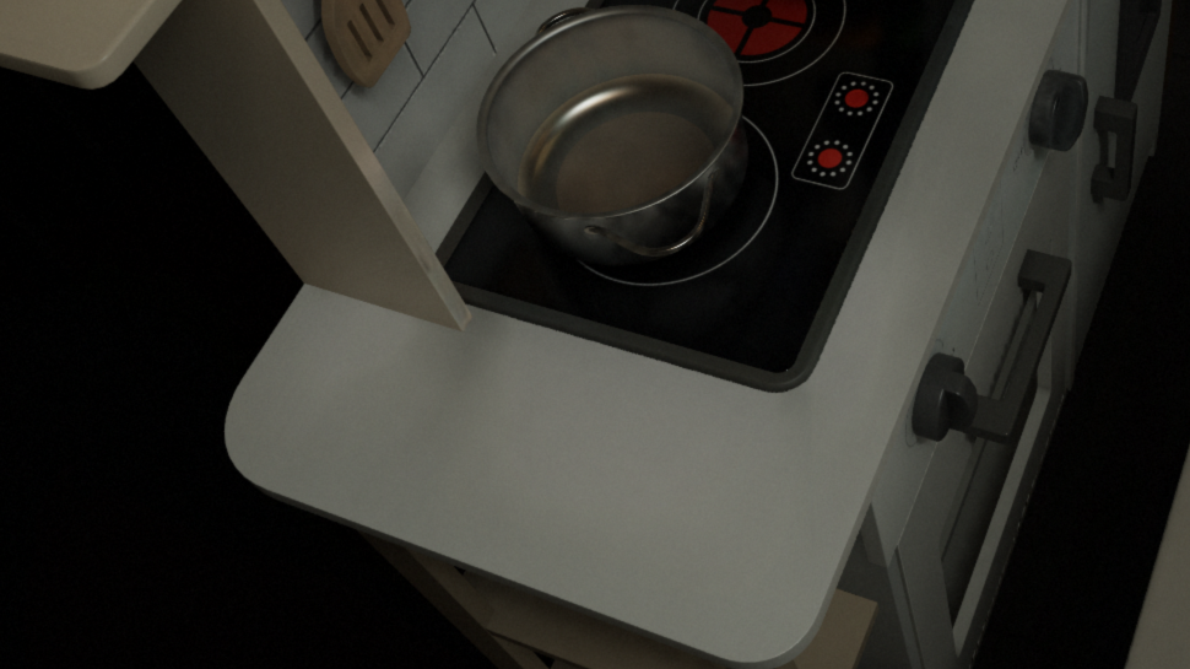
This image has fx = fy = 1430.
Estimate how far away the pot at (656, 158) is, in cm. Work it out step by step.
Real span ≈ 11.9 cm
Edge pixels: (477, 143), (744, 128)
Span in pixels = √((744 - 477)² + (143 - 128)²) = 267 px
Depth = focal length × real span / span in pixels = 1430 × 11.9 / 267 = 63.7 cm
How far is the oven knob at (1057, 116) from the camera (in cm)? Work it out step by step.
Real span ≈ 4.0 cm
Edge pixels: (1051, 149), (1066, 72)
Span in pixels = √((1066 - 1051)² + (149 - 72)²) = 78 px
Depth = focal length × real span / span in pixels = 1430 × 4.0 / 78 = 73.3 cm
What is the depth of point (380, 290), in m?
0.647
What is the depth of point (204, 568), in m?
1.233
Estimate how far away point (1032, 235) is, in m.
0.831
